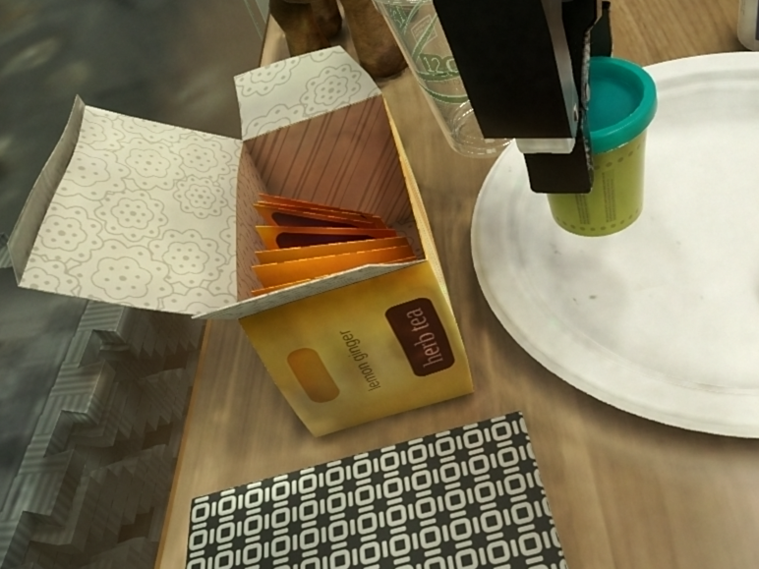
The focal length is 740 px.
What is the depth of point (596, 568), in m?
0.241
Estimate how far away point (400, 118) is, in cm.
45.2
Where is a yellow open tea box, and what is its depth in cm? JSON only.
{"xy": [300, 133], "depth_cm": 33.4}
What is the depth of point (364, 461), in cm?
22.2
